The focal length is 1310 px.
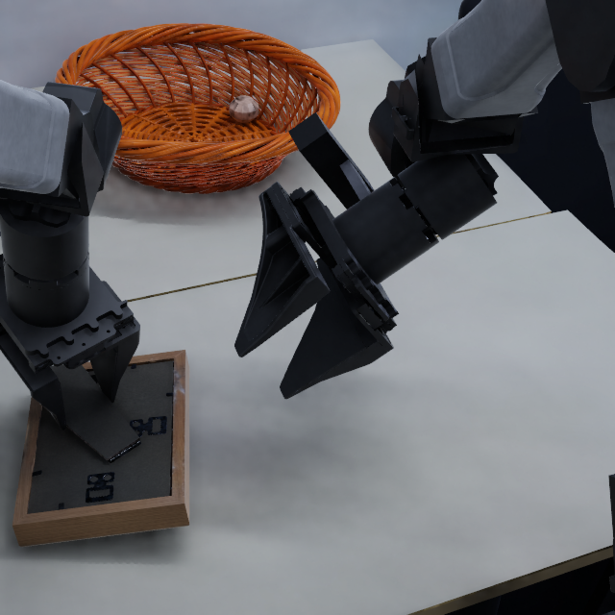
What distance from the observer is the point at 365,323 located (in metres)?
0.92

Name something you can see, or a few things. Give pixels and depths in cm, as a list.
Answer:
- wicker basket [185, 158]: 122.8 cm
- small pale ball [247, 110]: 139.7 cm

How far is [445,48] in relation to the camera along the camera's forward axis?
0.83 m

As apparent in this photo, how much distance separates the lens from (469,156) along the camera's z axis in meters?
0.91

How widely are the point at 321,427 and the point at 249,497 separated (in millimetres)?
99

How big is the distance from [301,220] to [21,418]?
285 mm

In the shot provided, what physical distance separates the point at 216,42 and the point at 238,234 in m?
0.27

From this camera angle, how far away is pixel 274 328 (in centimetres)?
89.1

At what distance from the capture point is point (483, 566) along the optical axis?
3.076 feet

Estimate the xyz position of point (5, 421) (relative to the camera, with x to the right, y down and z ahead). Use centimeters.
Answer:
(-23.6, 8.9, 102.3)

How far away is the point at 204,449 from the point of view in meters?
1.01

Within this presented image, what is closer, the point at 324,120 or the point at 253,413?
the point at 253,413

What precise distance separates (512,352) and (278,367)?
208 millimetres

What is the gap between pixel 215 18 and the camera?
1536 millimetres

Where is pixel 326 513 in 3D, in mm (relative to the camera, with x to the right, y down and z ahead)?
(14, 152, 968)

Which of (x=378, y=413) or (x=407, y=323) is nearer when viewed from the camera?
(x=378, y=413)

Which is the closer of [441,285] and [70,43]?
[441,285]

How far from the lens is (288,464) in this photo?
1.01 m
